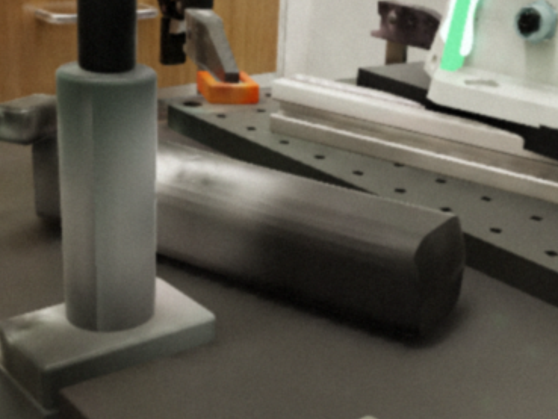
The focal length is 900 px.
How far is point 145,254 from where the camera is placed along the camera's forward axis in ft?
0.837

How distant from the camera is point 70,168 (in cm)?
24.2

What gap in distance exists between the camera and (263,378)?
0.252m

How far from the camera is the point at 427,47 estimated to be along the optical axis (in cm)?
64.3

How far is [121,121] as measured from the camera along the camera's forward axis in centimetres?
23.6

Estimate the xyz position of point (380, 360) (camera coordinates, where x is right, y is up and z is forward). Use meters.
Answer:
(0.030, -0.045, 0.265)

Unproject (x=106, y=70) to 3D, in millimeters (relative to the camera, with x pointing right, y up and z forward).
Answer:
(-43, 35, 236)

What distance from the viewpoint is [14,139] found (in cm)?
31.7

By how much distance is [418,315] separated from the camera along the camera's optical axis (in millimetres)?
271

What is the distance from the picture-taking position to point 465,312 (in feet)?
0.980

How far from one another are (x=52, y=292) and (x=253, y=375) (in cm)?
8.1
